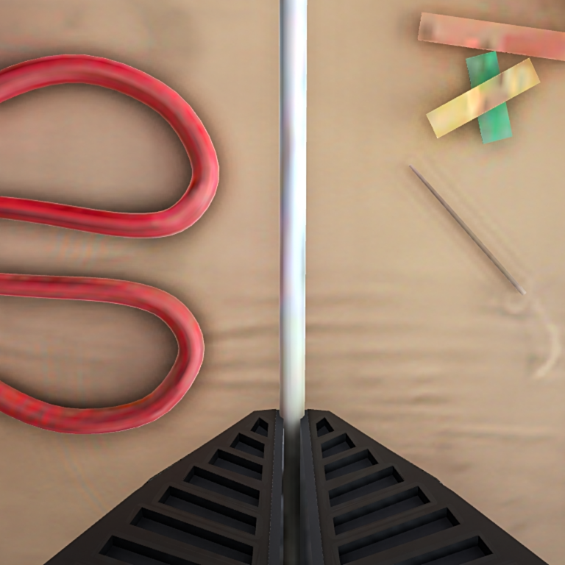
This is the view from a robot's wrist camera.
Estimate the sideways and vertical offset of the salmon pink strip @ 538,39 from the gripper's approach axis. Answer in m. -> 0.056 right, 0.069 up
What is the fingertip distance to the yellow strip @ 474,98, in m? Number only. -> 0.098
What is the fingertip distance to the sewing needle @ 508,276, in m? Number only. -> 0.087
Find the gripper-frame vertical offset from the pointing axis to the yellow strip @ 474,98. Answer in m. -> 0.056 up
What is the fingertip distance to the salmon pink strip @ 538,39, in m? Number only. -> 0.114
